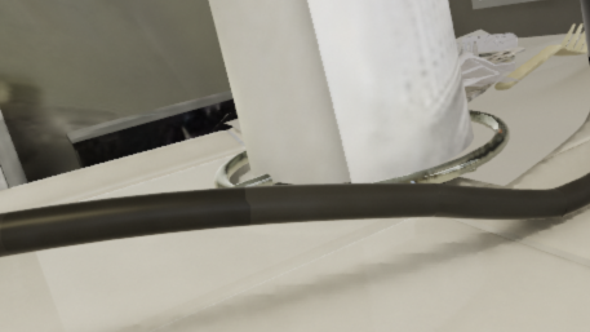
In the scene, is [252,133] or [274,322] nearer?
[274,322]

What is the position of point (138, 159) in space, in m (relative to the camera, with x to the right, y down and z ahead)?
(-0.084, -0.004, 0.307)

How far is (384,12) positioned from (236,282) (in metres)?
0.092

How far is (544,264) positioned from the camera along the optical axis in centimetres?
11.2

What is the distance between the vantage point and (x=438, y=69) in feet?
0.577

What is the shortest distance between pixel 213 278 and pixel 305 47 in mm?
79

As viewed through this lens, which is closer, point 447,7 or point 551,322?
point 551,322

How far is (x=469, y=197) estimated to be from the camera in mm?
114

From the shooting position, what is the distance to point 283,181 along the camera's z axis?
19.9 cm

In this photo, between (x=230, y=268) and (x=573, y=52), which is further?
(x=573, y=52)

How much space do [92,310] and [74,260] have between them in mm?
46

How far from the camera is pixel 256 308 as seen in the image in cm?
12.5

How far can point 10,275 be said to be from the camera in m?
0.185

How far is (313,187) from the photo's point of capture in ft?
0.346

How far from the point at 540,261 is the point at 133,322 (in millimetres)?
97

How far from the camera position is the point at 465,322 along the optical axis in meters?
0.099

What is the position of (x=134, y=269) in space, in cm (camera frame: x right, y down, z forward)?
(-4.7, 3.1, 16.6)
